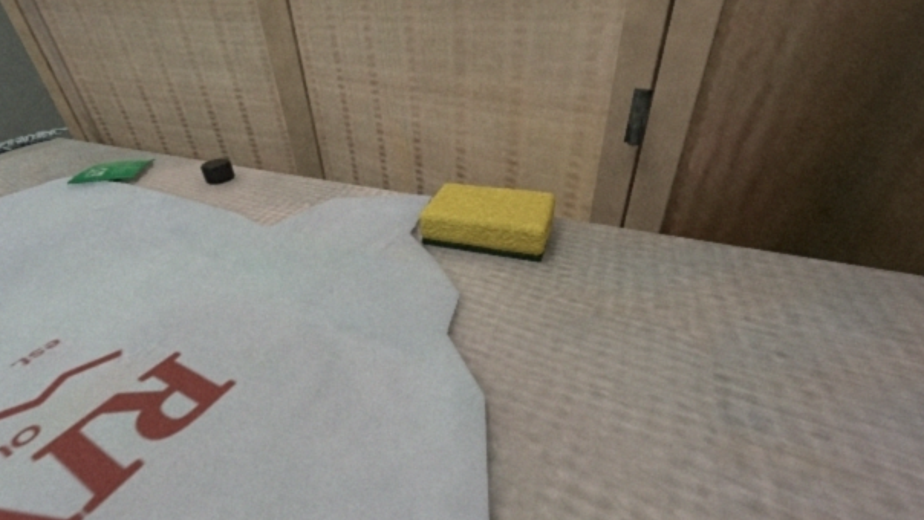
How long is the yellow sponge physically? Use a full sentence.
Answer:
The length of the yellow sponge is about 98 mm.
Need the closer of the green packet and the yellow sponge to the camera. Use a full sentence.
Answer:
Of the green packet and the yellow sponge, the shallower in depth is the yellow sponge.
